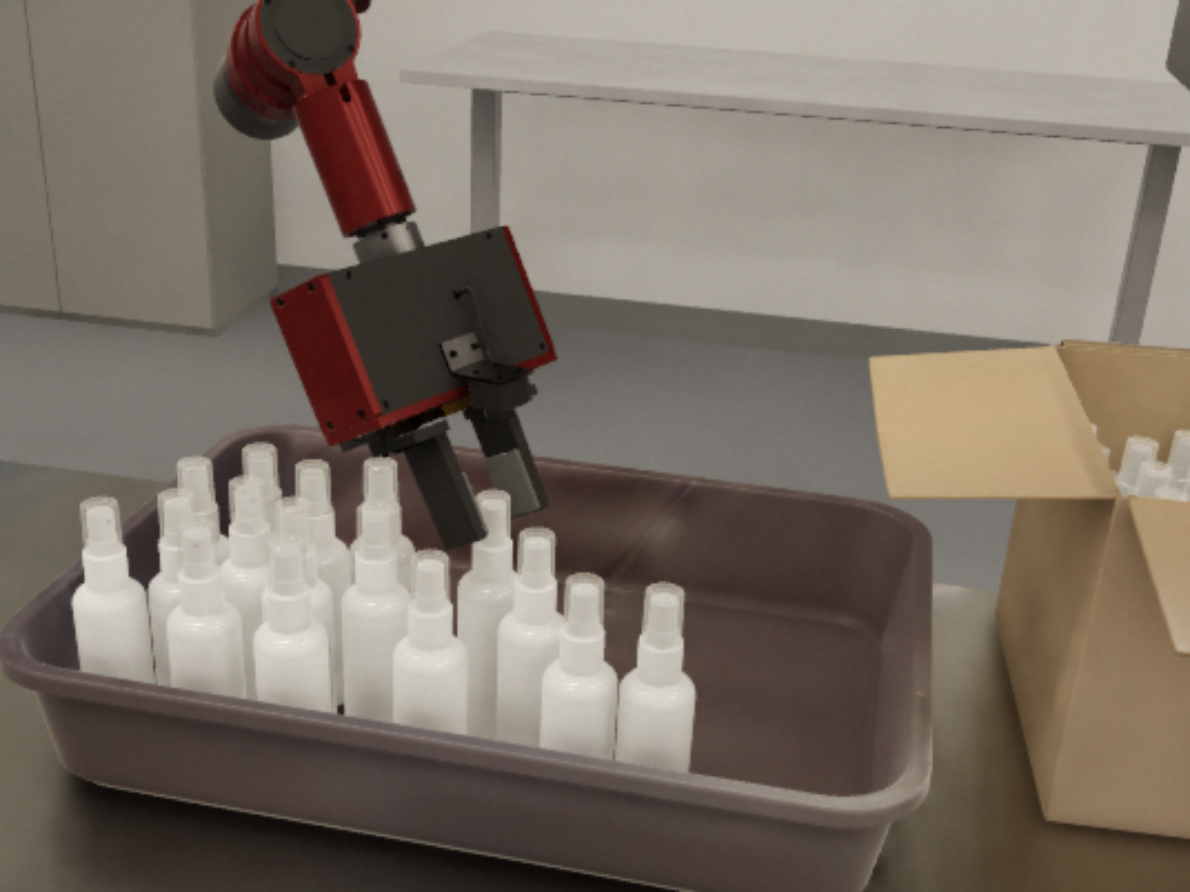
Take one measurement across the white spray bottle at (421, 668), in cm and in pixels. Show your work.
True size ~ 3.9 cm
Edge pixels: (393, 667), (468, 670)
Size in the image = sqrt((468 - 393)**2 + (670 - 667)**2) = 75 px
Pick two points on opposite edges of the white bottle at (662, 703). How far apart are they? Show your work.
True size ~ 3.8 cm
Edge pixels: (619, 699), (694, 706)
Size in the image = sqrt((694 - 619)**2 + (706 - 699)**2) = 75 px
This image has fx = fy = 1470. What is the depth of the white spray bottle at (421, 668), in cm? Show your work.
Depth = focal length * true size / size in the image = 1470 * 3.9 / 75 = 76.4 cm
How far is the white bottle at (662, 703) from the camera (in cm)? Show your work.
Depth = focal length * true size / size in the image = 1470 * 3.8 / 75 = 74.5 cm
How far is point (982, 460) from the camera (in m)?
0.793
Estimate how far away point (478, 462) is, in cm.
105.2
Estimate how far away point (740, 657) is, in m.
0.977
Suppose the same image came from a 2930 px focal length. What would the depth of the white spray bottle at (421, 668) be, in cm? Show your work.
Depth = focal length * true size / size in the image = 2930 * 3.9 / 75 = 152.4 cm
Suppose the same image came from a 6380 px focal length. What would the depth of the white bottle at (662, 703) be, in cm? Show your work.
Depth = focal length * true size / size in the image = 6380 * 3.8 / 75 = 323.3 cm
